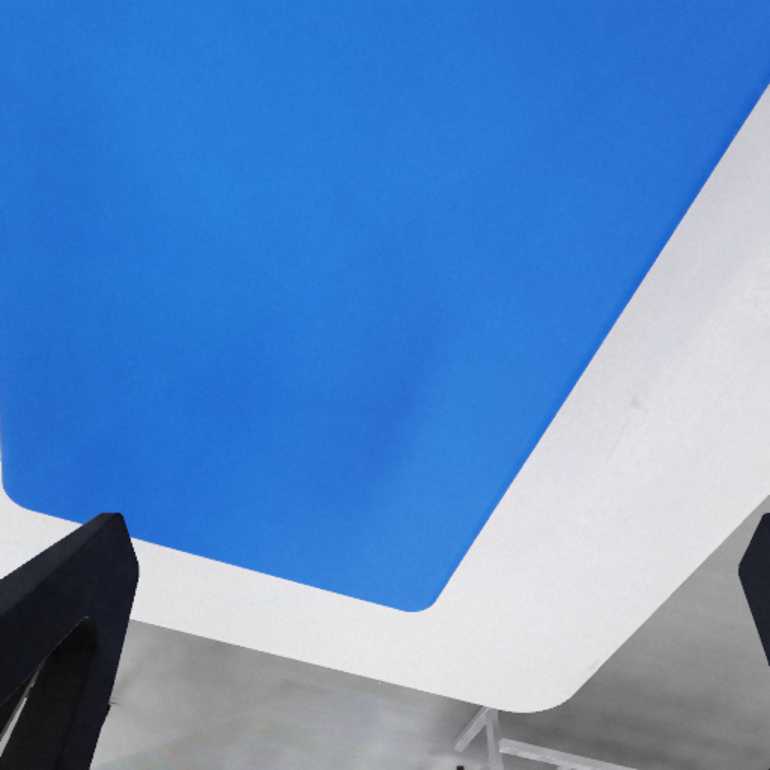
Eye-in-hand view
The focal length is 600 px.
- pixel (736,179) separation from fingertips: 21.7 centimetres
- forward gap from the gripper tips along the approach axis to pixel (463,460): 10.1 centimetres
- end effector lateral offset to pixel (227,3): 4.6 centimetres left
- end effector lateral offset to pixel (463,460): 2.0 centimetres right
- forward distance from the gripper tips along the approach axis to pixel (227,3): 10.3 centimetres
